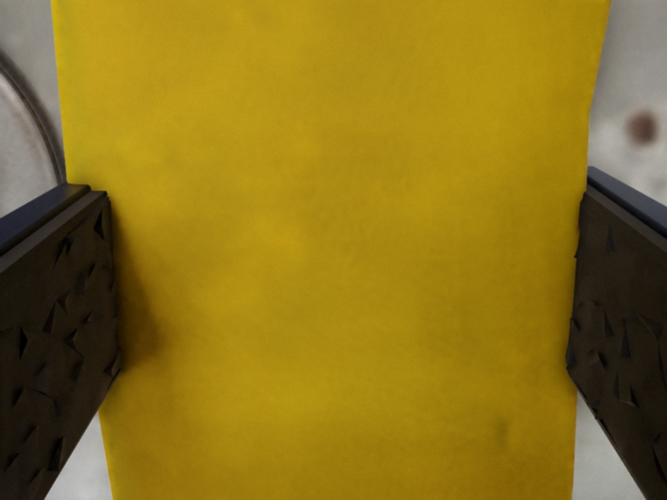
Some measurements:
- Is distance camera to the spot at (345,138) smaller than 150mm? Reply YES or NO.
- YES
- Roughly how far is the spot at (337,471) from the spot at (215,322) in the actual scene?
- 28mm
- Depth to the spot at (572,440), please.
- 84mm
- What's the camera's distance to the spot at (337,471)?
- 84mm
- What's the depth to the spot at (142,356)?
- 81mm
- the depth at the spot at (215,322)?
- 80mm
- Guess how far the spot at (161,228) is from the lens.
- 77mm
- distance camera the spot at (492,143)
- 75mm
